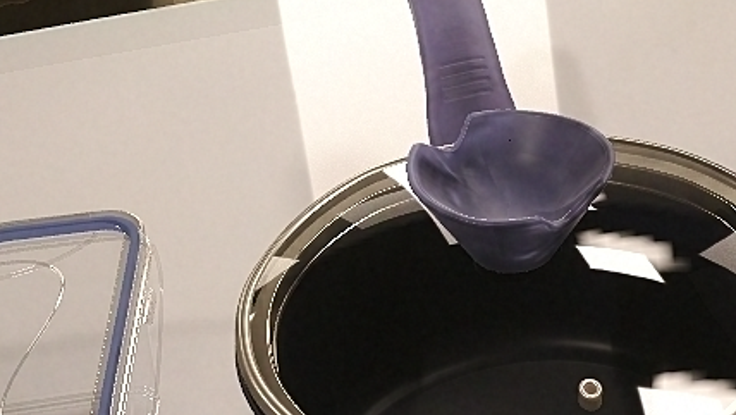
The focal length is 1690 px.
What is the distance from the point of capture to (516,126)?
491 mm

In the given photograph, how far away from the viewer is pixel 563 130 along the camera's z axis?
1.588ft

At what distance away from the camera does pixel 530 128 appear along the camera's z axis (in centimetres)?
48.9

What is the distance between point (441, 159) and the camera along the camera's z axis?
48.5 centimetres

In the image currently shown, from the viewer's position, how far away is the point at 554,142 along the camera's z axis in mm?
485

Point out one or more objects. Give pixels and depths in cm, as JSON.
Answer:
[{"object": "cookware", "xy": [496, 377], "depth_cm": 45.0}]

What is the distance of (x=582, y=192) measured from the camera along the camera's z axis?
18.23 inches

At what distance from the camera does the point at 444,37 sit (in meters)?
0.611

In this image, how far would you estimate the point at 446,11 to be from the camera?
24.55 inches

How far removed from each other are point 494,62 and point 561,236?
0.149 metres

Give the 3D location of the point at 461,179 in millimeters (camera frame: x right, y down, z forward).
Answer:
(27, -8, 485)

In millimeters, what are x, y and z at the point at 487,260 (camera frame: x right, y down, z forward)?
(33, 15, 471)
